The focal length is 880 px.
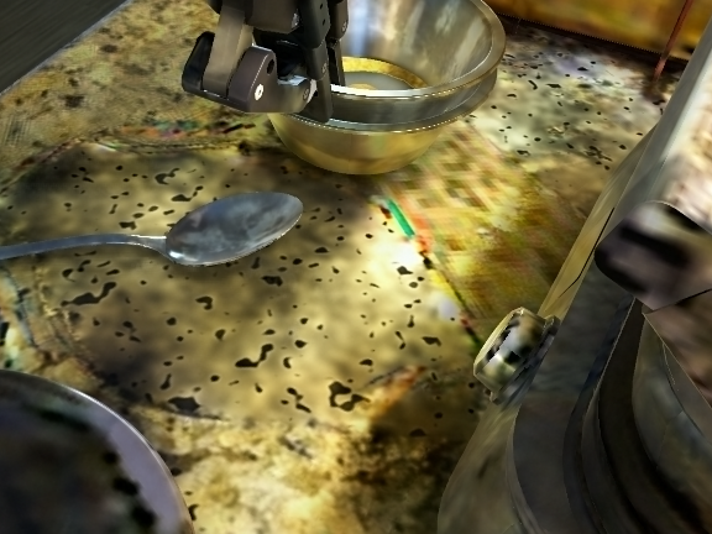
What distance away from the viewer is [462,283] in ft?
1.334

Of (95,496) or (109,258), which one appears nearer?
(95,496)

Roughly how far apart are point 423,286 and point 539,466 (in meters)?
0.161

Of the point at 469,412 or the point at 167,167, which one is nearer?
the point at 469,412

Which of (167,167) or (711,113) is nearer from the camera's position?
(711,113)

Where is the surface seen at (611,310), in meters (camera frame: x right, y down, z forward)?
(0.086, 0.015, 0.297)

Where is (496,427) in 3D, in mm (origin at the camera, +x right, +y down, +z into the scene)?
(46, 53, 288)

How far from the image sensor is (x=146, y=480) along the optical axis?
0.282 metres

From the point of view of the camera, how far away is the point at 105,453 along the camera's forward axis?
0.287 meters

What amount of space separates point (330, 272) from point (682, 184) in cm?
27.6

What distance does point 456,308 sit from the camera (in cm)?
39.5

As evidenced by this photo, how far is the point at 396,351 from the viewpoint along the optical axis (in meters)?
0.373

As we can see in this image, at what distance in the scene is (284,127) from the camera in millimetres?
436

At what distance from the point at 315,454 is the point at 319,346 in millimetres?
53

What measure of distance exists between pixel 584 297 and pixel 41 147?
289 millimetres

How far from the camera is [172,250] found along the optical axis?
39.8cm

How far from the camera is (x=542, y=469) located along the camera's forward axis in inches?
9.84
